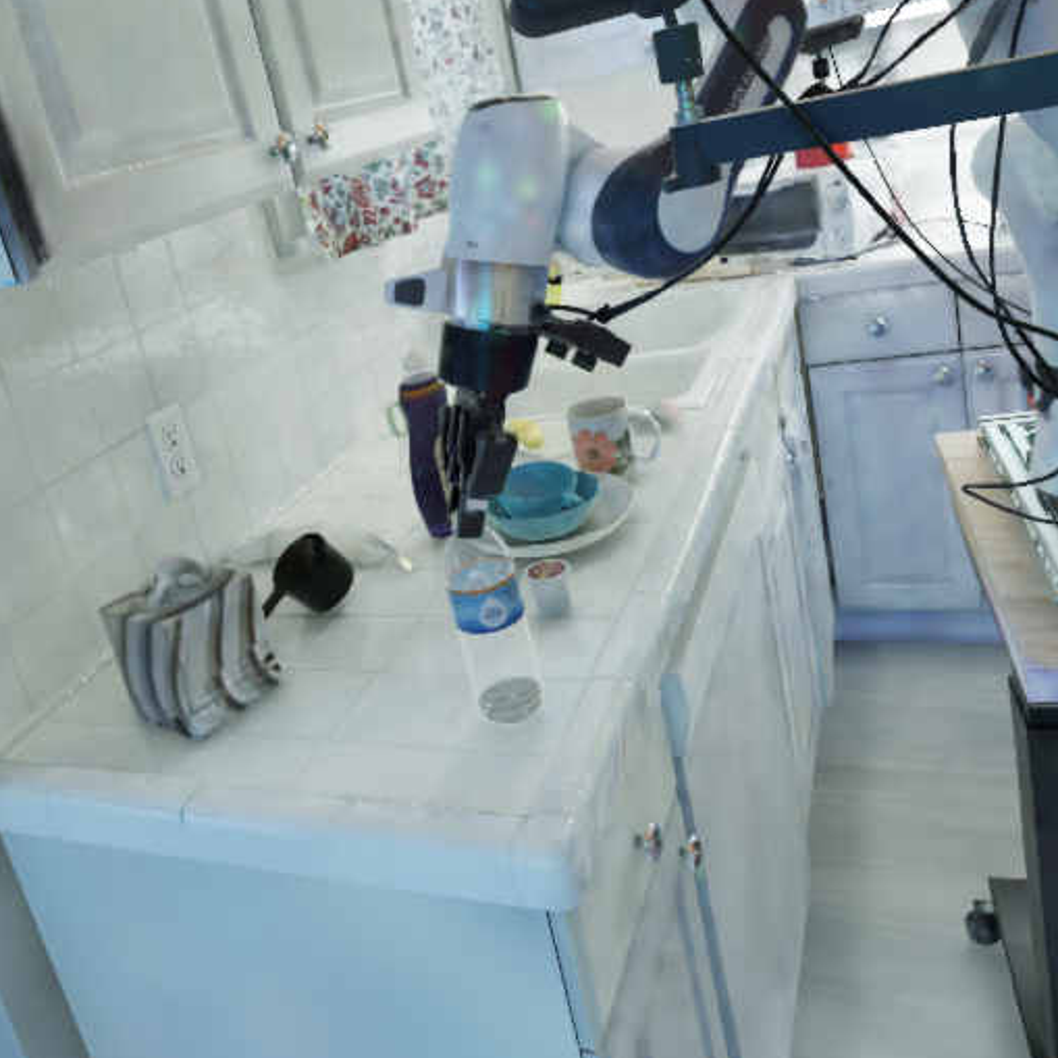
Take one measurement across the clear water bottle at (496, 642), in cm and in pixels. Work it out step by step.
Actual size: about 17.4 cm
Endpoints: (470, 538), (517, 725)
Apparent size = sqrt((517 - 470)^2 + (725 - 538)^2) = 193 px
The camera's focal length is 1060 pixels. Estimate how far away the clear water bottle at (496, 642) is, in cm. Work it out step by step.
Depth = focal length * actual size / apparent size = 1060 * 17.4 / 193 = 95.6 cm
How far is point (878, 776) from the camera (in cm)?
207.5
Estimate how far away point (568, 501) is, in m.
1.262
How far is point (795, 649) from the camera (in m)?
1.860
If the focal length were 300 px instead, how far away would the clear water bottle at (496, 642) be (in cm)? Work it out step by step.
Depth = focal length * actual size / apparent size = 300 * 17.4 / 193 = 27.0 cm
